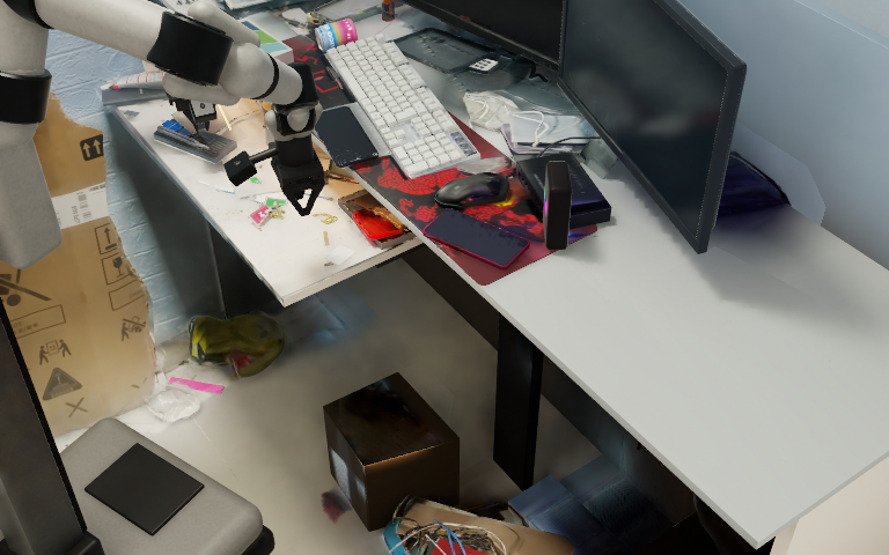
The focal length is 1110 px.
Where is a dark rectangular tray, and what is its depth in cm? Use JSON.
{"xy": [427, 41], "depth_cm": 217.4}
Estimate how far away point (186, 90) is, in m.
1.321
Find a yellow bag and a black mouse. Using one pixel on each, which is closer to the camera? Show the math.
Yellow bag: pixel (240, 345), depth ≈ 278.2 cm
Black mouse: pixel (494, 186), depth ≈ 177.8 cm
Depths: 177.8 < 278.2
Closer to the camera: black mouse
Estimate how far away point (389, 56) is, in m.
2.097
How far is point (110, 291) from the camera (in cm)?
252.6
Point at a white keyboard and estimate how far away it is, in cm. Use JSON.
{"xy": [405, 108], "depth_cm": 196.9}
